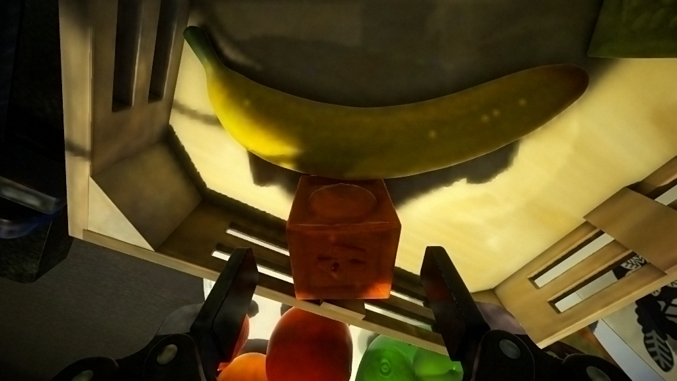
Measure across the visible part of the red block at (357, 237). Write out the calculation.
True span ≈ 5.3 cm
Endpoints: (286, 237), (399, 237)
Span in the image = 399 - 286 = 113 px
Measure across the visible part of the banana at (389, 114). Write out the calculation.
True span ≈ 14.7 cm
Endpoints: (208, 96), (535, 129)
Span in the image = √((535 - 208)² + (129 - 96)²) = 329 px
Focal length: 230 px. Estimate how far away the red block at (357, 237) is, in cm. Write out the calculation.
Distance from the camera = focal length × true span / span in the image = 230 × 5.3 / 113 = 10.8 cm
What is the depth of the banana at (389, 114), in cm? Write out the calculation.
Distance from the camera = focal length × true span / span in the image = 230 × 14.7 / 329 = 10.3 cm
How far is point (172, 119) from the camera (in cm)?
13.2
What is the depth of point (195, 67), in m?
0.119
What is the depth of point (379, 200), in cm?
12.8
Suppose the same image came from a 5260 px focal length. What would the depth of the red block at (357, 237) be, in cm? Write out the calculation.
Distance from the camera = focal length × true span / span in the image = 5260 × 5.3 / 113 = 246.7 cm
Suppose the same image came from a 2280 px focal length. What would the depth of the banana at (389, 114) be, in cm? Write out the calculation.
Distance from the camera = focal length × true span / span in the image = 2280 × 14.7 / 329 = 101.9 cm
